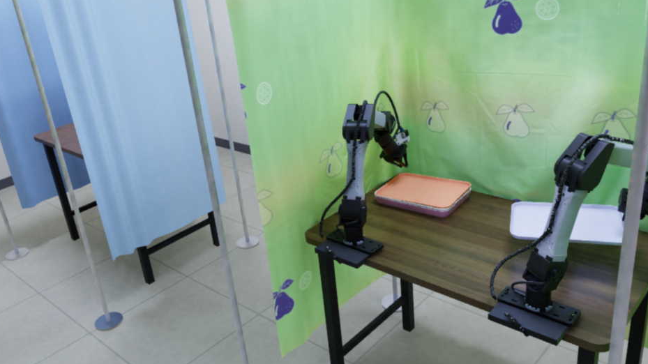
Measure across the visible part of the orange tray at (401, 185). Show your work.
Actual size: about 30.8 cm
Edges: (384, 184), (461, 196)
Size in pixels = sqrt((461 - 384)^2 + (196 - 184)^2) = 78 px
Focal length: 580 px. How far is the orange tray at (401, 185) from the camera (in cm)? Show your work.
Depth = focal length * actual size / size in pixels = 580 * 30.8 / 78 = 229.0 cm
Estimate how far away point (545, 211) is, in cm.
179.7
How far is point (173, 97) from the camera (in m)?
3.036
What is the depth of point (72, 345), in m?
2.811
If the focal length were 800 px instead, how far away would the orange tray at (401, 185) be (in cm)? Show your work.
Depth = focal length * actual size / size in pixels = 800 * 30.8 / 78 = 315.9 cm
